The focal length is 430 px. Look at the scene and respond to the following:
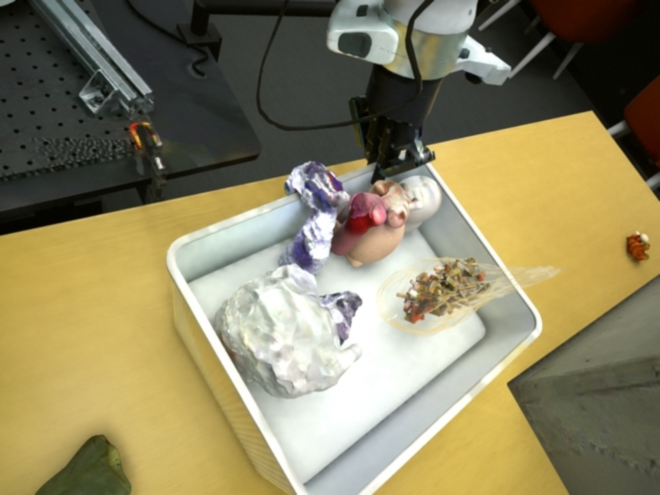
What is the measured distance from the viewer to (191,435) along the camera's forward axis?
1.620 feet

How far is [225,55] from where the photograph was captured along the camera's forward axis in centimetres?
178.5

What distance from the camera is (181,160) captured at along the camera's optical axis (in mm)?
641

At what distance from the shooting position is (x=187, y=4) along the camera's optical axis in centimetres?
182.4

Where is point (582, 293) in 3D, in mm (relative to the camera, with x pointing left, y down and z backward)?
(-508, 93, -864)

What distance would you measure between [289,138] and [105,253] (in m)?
1.268

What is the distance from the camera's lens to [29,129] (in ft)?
1.839

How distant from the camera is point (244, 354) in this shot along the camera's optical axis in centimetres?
39.1

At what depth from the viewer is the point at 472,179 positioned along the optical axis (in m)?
0.884

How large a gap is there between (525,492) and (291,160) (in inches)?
52.68

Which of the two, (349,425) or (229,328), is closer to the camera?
(229,328)

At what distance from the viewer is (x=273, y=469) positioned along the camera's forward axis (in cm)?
41.5

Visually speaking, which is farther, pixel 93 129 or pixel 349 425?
pixel 93 129

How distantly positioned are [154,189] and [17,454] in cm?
35.3

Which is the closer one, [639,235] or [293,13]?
[293,13]

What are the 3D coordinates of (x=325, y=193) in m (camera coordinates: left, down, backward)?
(0.005, -0.058, -0.463)

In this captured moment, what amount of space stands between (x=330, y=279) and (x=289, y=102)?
4.698 ft
